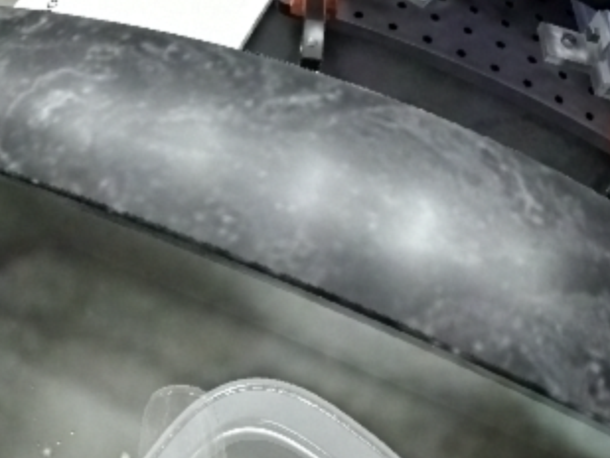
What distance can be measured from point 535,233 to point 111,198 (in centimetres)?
15.7

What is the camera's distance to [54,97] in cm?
20.3

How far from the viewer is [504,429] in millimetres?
267

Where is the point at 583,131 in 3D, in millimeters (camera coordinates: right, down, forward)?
(201, -76, 348)

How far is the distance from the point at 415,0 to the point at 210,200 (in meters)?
0.27

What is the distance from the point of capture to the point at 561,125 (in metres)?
0.35

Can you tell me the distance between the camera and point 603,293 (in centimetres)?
18.2

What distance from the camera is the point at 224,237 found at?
181 mm

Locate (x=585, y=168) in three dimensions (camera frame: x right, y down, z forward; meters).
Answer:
(0.200, -0.050, 0.346)

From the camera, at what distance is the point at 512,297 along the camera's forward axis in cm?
17.9

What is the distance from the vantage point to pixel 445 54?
1.168ft

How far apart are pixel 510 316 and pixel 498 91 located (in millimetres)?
233

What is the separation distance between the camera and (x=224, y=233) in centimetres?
18.2

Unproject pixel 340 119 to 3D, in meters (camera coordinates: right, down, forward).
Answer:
(0.014, -0.042, 0.202)

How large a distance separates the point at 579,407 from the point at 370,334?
0.302 feet

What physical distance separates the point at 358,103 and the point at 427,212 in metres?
0.05

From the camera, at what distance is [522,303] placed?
178 millimetres

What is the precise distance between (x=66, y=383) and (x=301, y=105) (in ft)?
0.73
